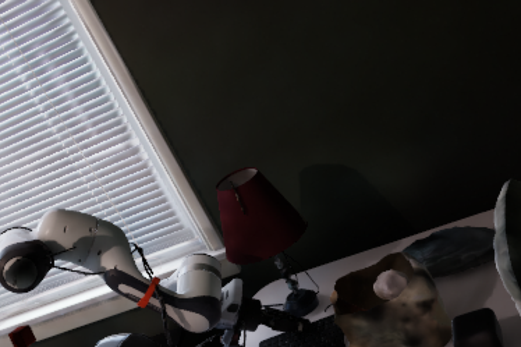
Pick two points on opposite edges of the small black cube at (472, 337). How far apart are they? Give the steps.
Physical span ≈ 9.5 cm
Opposite edges: (452, 343), (501, 330)
Apparent span = √((501 - 452)² + (343 - 330)²) = 51 px
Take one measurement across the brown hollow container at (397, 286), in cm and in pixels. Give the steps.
Physical span ≈ 20.8 cm
Opposite edges: (343, 333), (438, 290)
Apparent span = √((438 - 343)² + (333 - 290)²) = 104 px
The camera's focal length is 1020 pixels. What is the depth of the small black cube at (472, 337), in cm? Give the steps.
Depth = focal length · physical span / apparent span = 1020 · 9.5 / 51 = 190.0 cm
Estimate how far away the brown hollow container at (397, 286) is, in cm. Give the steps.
Depth = focal length · physical span / apparent span = 1020 · 20.8 / 104 = 204.0 cm
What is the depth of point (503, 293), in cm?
209.5
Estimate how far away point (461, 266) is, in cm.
222.8
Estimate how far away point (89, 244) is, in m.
2.108
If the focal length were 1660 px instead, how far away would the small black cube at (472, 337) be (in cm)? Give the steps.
Depth = focal length · physical span / apparent span = 1660 · 9.5 / 51 = 309.2 cm
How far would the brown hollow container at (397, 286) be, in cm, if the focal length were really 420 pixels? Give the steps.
Depth = focal length · physical span / apparent span = 420 · 20.8 / 104 = 84.0 cm
